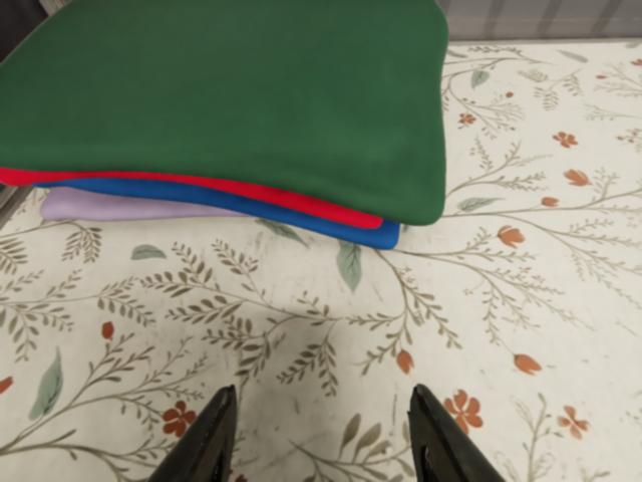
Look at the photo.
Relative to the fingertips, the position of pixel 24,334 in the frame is higher.
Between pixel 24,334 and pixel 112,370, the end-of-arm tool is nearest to pixel 112,370.
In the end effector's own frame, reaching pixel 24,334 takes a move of 16 centimetres to the left, 3 centimetres down and 6 centimetres forward.
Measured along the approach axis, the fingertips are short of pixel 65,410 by 3 centimetres.
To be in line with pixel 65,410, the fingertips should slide 12 centimetres to the left.
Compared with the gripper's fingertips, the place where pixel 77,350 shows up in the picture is higher.
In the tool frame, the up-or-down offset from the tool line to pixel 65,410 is 5 centimetres down.
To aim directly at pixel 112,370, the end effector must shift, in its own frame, down.
